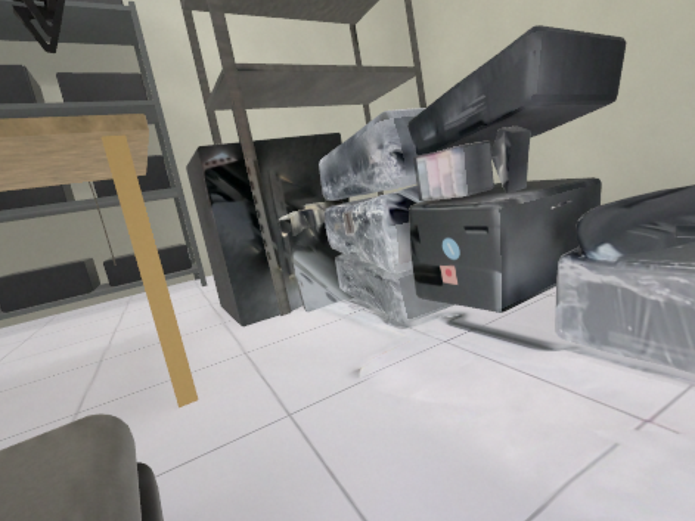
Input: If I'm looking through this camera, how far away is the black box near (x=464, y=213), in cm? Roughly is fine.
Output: ~70 cm
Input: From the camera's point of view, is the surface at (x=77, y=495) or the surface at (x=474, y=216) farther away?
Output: the surface at (x=474, y=216)
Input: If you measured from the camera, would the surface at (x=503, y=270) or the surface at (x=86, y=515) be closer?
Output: the surface at (x=86, y=515)
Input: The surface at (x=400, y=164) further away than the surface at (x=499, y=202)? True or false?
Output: true
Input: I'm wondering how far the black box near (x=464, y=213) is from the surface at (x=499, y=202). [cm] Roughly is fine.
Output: ~8 cm
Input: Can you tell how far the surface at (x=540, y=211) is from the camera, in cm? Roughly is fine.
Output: ~70 cm
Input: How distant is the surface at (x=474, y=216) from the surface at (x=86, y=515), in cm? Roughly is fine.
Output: ~66 cm
